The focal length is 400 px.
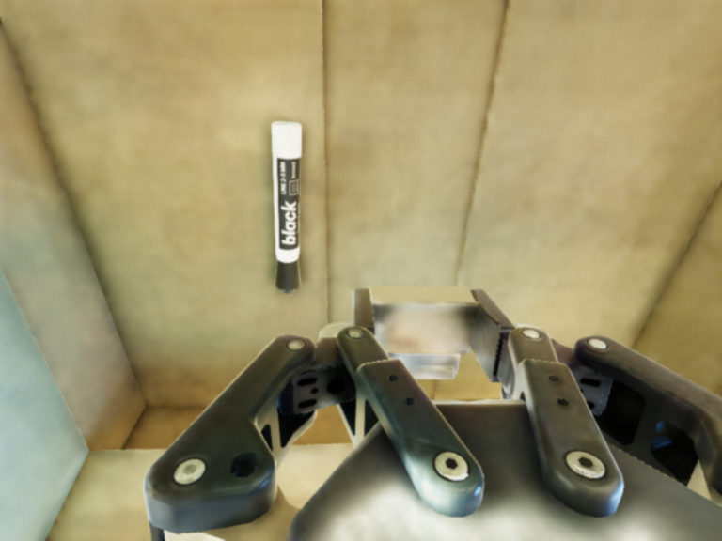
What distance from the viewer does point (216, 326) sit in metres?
0.323

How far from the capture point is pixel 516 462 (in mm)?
79

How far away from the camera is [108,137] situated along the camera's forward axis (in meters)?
0.245

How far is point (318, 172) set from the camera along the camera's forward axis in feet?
0.862

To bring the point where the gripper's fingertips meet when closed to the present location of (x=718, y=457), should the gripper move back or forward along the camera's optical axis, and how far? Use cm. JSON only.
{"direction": "back", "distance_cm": 9.0}

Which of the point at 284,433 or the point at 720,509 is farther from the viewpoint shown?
the point at 284,433

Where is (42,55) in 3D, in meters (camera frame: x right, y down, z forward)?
(-0.178, -0.120, 0.222)

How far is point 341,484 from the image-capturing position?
73 millimetres

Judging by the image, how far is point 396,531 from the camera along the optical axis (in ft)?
0.212

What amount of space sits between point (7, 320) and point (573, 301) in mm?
381

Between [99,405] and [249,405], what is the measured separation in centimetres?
27.8

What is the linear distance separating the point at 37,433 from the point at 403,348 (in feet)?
0.724

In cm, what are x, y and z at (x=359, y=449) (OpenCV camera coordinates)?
(0.0, 3.8, 8.4)

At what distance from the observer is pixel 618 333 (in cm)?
35.2

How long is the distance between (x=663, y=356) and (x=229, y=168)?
0.370m

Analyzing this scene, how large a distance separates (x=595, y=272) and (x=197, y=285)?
0.312 metres

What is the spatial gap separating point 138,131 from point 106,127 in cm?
1.9

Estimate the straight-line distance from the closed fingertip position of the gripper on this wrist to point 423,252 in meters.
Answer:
0.137

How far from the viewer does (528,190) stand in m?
0.277

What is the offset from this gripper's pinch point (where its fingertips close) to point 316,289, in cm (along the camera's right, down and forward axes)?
(-5.9, -0.1, 13.9)

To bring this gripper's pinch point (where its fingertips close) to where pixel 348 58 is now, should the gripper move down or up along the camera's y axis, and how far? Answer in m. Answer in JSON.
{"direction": "up", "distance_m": 0.141}

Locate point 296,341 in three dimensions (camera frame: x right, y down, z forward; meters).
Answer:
(-0.019, 0.021, 0.117)

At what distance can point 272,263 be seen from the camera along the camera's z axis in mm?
296

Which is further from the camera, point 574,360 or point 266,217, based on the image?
point 266,217

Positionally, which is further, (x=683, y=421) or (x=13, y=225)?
(x=13, y=225)

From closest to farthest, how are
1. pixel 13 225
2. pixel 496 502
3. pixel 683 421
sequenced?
pixel 496 502
pixel 683 421
pixel 13 225

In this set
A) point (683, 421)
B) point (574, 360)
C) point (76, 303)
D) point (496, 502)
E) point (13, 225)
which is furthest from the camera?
point (76, 303)
